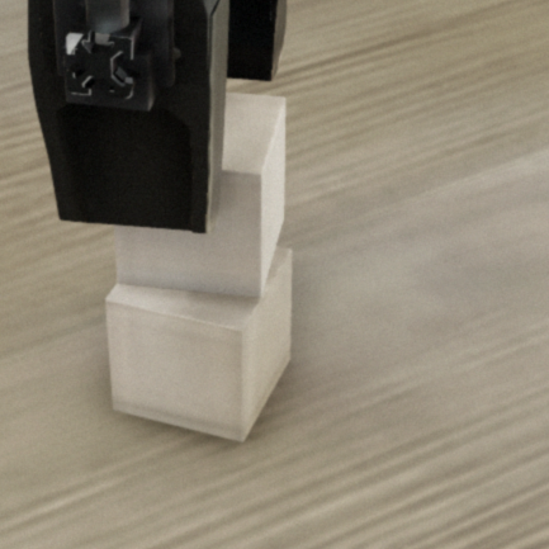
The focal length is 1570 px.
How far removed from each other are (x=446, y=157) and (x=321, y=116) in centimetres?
3.7

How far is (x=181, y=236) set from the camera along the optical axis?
0.967ft

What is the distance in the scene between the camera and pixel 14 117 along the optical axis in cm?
41.4

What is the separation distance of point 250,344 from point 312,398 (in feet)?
0.09

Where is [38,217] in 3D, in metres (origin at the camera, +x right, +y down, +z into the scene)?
(-0.057, -0.014, 0.375)

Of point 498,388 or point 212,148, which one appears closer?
point 212,148

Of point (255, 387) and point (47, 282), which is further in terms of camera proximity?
point (47, 282)

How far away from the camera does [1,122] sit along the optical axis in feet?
1.35

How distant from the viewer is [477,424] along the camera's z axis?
0.32m

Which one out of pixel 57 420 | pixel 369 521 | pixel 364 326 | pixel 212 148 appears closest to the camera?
pixel 212 148

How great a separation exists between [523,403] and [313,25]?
17.3 cm

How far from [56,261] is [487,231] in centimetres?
10.1

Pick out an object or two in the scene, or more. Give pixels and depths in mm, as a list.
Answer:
- pale cube (232,359): 298 mm

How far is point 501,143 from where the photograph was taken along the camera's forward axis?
404 mm

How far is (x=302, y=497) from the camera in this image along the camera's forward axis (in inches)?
11.70

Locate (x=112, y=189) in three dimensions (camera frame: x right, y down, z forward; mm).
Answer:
(-28, -15, 269)

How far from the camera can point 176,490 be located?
0.30 metres

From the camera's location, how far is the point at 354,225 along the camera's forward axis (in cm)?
37.3
